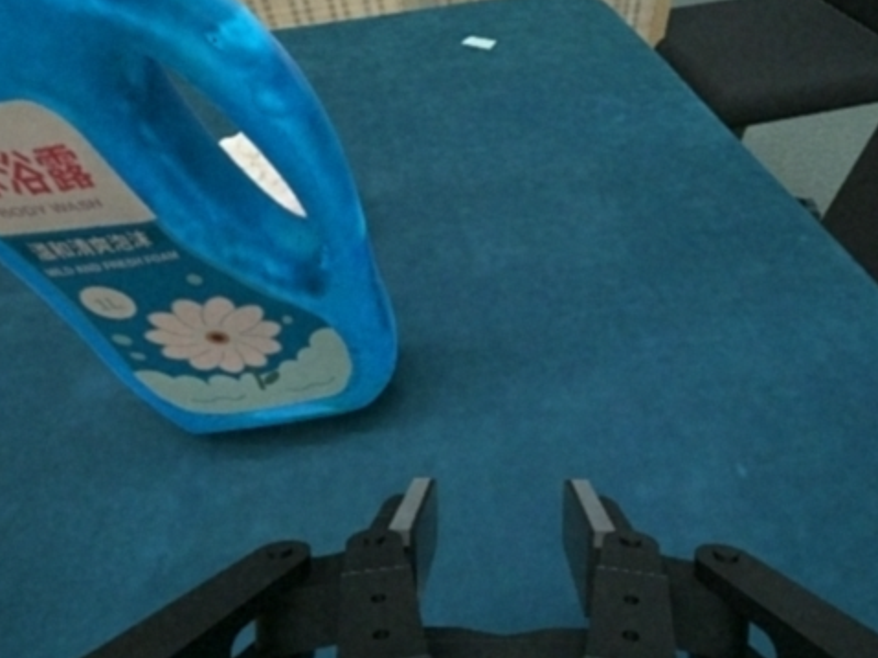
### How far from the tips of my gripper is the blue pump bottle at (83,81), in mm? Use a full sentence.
The blue pump bottle at (83,81) sits 174 millimeters from the gripper's fingertips.

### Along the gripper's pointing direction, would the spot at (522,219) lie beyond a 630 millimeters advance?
No

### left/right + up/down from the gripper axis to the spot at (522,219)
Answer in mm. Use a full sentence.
The alignment correction needed for the spot at (522,219) in gripper coordinates is 20 millimeters right and 125 millimeters up.

